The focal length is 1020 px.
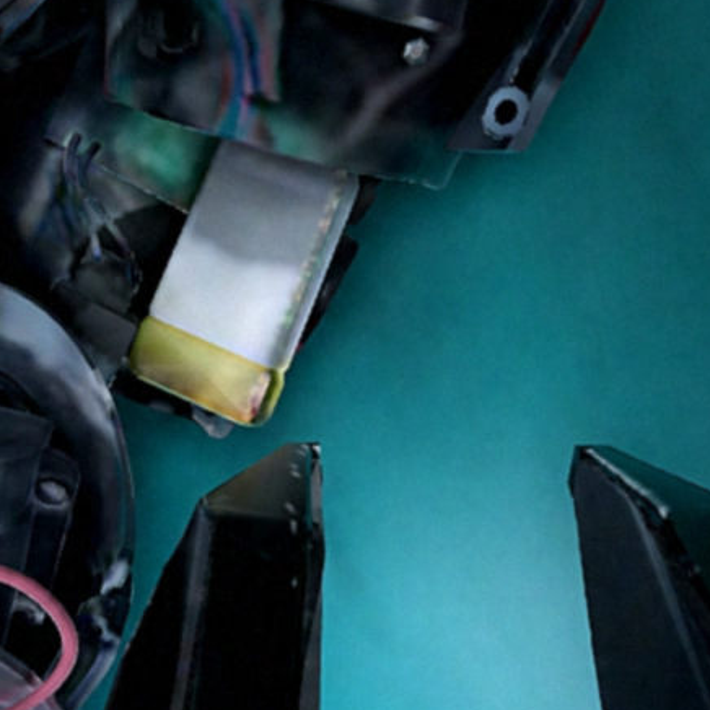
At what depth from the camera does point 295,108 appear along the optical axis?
11.8 centimetres

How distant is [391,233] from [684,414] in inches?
2.06

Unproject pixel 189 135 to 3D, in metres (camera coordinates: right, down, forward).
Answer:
(-0.021, -0.028, 0.134)

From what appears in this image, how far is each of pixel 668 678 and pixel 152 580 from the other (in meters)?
0.094

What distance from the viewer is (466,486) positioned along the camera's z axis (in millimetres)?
153

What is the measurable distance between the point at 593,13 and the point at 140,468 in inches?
3.32

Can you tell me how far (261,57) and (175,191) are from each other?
25mm

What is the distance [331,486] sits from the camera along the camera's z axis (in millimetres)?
150

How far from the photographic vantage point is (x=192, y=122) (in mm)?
120

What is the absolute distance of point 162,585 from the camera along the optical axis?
7.5 centimetres

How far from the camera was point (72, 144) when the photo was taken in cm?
12.9

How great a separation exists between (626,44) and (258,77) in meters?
0.057

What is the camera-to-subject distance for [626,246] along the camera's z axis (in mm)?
150

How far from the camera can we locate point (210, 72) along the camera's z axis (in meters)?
0.118

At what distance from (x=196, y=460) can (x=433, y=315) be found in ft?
0.133

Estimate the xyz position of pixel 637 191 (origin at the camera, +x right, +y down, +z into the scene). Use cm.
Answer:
(4.0, -2.3, 14.9)

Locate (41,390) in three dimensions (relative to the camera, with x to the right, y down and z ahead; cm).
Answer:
(-3.9, 0.4, 12.7)

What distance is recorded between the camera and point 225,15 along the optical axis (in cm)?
11.7
